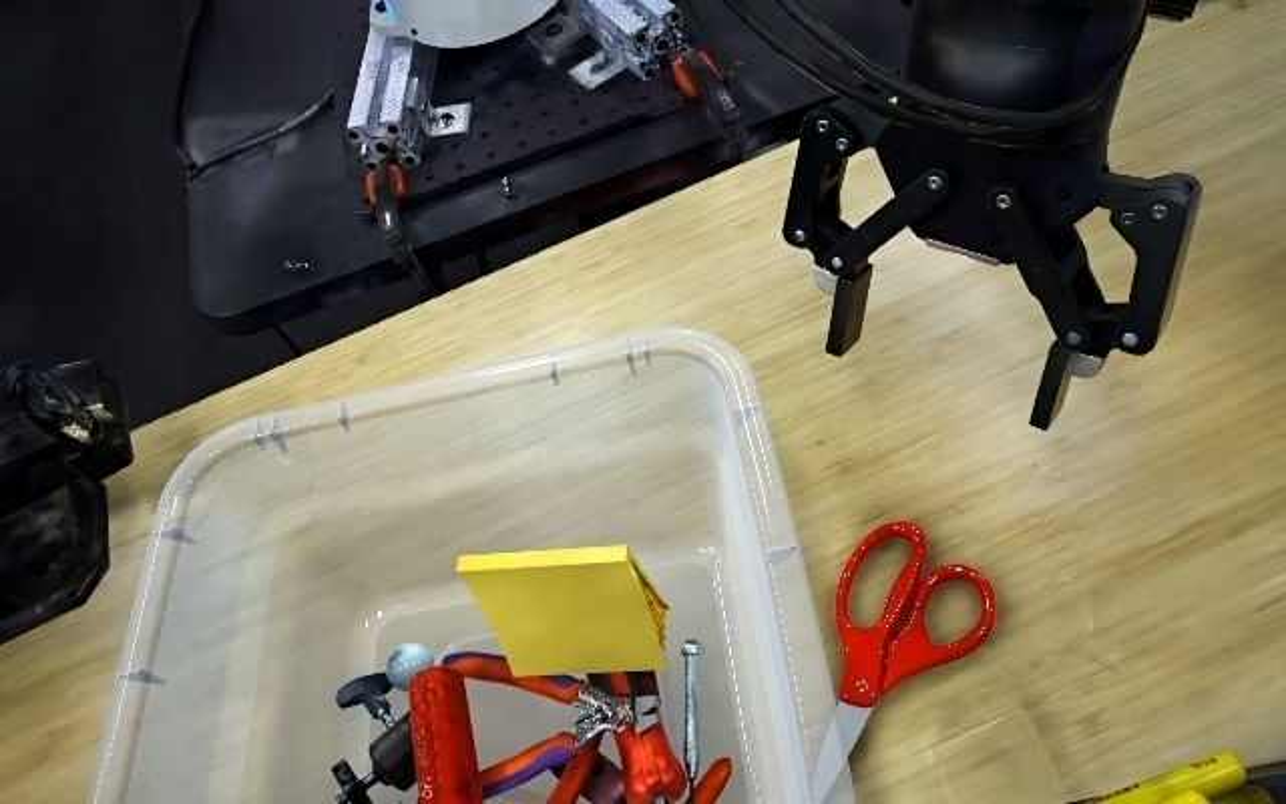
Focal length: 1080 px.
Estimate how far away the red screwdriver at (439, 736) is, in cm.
48.6
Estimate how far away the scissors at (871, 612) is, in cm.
50.1
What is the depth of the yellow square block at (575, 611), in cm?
50.4
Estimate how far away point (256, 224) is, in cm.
86.7
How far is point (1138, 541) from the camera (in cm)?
51.2
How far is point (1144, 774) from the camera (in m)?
0.456
